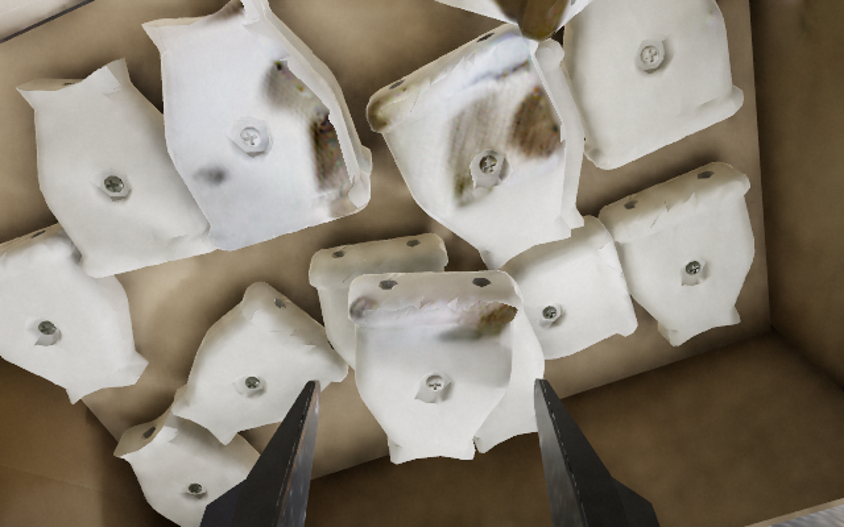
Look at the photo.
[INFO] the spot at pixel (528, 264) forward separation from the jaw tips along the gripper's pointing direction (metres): 0.04
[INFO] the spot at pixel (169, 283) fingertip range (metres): 0.08
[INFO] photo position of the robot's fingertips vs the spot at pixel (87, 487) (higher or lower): higher
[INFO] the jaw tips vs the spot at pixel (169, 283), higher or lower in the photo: lower
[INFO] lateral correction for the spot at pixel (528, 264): right
